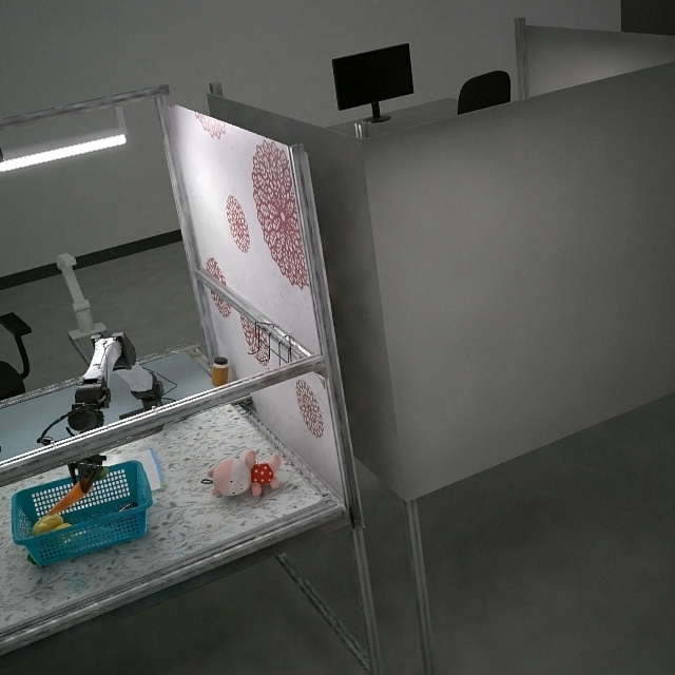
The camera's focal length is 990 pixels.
[request] Depth-wise, which is further back, the blue plastic basket located at (22, 501) or point (383, 638)? Format: JSON
[reply] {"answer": "point (383, 638)"}
[request] Depth-wise, which is further back, point (383, 336) or point (8, 372)? Format: JSON
[reply] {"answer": "point (8, 372)"}
[request] Depth-wise, which is further back, point (562, 117) or point (222, 246)? Format: JSON
[reply] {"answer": "point (222, 246)"}
[request] Depth-wise, which is further back, point (550, 504) or point (251, 454)? Format: JSON
[reply] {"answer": "point (550, 504)"}
[request] The blue plastic basket located at (22, 501) to the pink plush toy located at (235, 470), how far, in metres? No need to be exact. Format: JSON
[reply] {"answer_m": 0.6}
